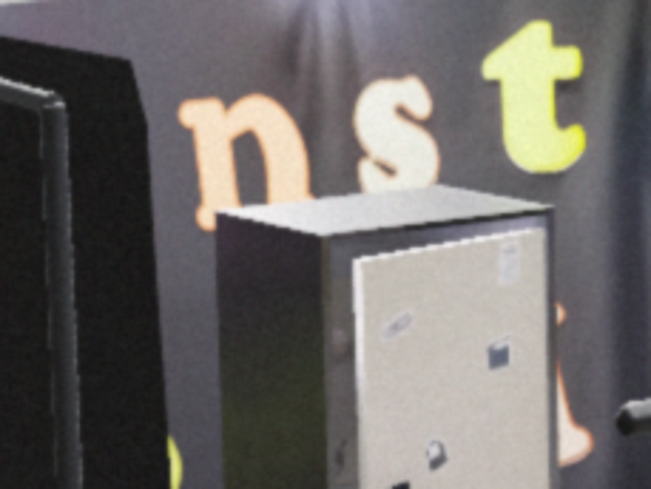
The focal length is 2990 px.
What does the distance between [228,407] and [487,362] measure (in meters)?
0.414

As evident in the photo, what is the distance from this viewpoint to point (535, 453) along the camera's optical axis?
174.49 inches

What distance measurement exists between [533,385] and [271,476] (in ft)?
1.339

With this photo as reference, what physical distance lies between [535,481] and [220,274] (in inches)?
22.11

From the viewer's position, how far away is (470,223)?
14.190ft

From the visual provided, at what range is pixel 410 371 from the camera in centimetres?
424.4

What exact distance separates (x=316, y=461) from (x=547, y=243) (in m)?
0.477

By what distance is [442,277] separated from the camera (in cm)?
426.7

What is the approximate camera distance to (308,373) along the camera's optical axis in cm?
426.9

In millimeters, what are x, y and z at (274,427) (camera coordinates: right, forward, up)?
(-75, 4374, -269)

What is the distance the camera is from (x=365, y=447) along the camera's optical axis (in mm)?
4201

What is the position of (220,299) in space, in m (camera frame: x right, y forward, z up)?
(-0.158, 4.478, -0.083)

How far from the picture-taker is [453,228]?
4.338 m

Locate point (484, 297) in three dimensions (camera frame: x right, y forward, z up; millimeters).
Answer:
(230, 4328, -76)

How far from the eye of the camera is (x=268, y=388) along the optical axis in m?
4.376

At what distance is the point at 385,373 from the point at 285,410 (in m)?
0.200

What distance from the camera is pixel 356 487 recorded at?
15.249ft

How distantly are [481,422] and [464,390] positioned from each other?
0.061m
